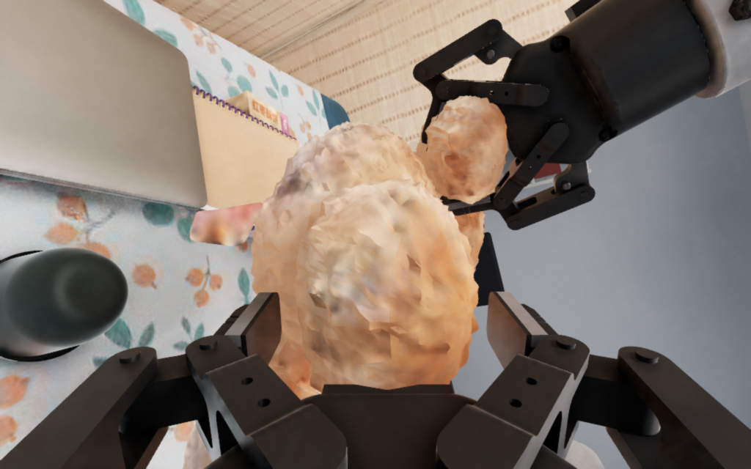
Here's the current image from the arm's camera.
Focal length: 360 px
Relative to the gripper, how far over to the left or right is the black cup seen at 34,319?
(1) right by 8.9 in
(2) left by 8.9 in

(2) left by 8.9 in

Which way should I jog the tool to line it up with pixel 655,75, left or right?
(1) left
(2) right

(2) right

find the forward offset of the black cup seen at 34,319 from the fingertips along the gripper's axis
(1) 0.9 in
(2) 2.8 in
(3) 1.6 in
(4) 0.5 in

(2) 2.8 in

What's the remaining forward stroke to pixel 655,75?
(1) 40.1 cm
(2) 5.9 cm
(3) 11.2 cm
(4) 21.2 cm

(2) 5.9 cm

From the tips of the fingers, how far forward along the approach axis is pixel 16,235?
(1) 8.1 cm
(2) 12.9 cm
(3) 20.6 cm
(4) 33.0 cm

(2) 12.9 cm

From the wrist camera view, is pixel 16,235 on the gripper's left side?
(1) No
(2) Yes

(2) Yes

